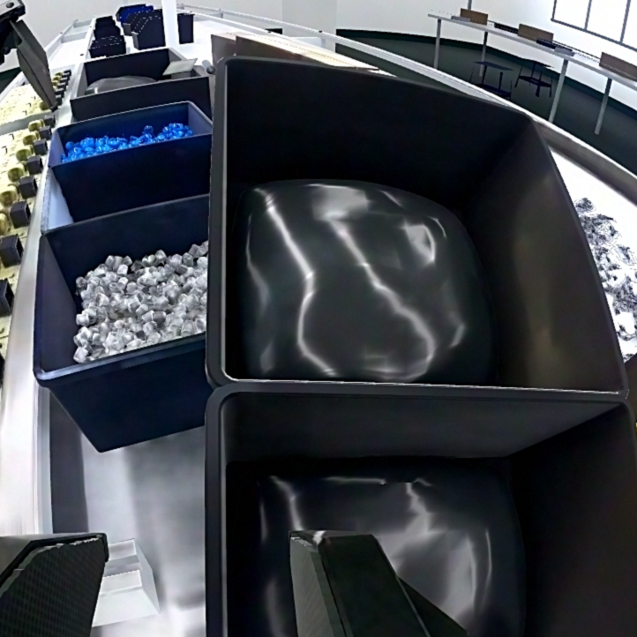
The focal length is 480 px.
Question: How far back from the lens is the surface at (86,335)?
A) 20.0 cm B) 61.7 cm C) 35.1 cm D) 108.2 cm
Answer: A

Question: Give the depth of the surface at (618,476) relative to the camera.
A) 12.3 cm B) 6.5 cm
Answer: A

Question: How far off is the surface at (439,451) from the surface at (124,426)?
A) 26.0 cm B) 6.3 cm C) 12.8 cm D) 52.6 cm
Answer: C

